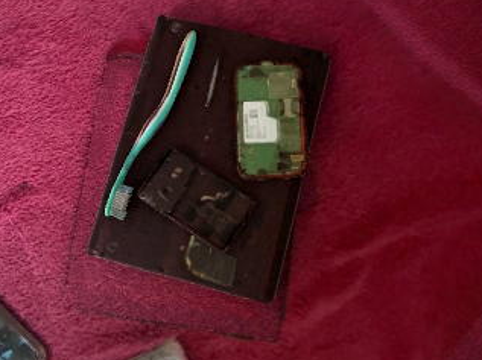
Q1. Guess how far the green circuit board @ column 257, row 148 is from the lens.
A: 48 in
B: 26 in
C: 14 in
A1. C: 14 in

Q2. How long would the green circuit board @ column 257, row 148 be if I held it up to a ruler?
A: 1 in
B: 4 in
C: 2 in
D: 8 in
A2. B: 4 in

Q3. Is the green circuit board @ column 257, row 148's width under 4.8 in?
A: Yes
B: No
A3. A: Yes

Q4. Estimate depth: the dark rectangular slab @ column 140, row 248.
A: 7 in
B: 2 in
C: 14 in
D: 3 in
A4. C: 14 in

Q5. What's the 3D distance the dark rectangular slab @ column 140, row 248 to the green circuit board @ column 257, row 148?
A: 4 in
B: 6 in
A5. B: 6 in

